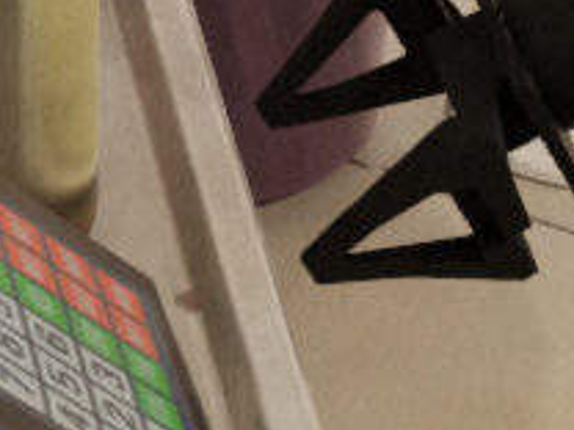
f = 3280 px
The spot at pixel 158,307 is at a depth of 0.84 metres.
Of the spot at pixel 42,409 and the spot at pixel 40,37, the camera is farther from the spot at pixel 40,37.
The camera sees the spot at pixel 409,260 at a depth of 1.17 metres.
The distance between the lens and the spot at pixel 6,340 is 0.74 metres.
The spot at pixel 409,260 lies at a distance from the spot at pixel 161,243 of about 0.24 metres.
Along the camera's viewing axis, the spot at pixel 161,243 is 0.94 metres out.
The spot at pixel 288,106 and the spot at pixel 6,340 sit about 0.51 metres from each other.
